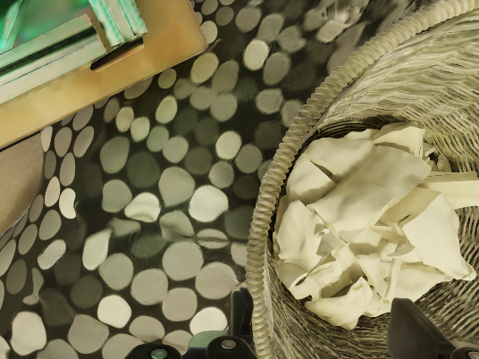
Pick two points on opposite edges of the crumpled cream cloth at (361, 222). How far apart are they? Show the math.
Actual size ≈ 19.2 cm
Edges: (272, 259), (477, 175)
Size in the image = √((477 − 272)² + (259 − 175)²) = 222 px
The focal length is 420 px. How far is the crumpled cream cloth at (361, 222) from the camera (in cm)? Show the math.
Depth = focal length × actual size ÷ size in the image = 420 × 19.2 ÷ 222 = 36.3 cm
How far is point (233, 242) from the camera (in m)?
0.463
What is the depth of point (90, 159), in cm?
51.8
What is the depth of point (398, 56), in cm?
21.6
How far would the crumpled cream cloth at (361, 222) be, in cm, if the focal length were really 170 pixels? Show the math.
Depth = focal length × actual size ÷ size in the image = 170 × 19.2 ÷ 222 = 14.7 cm
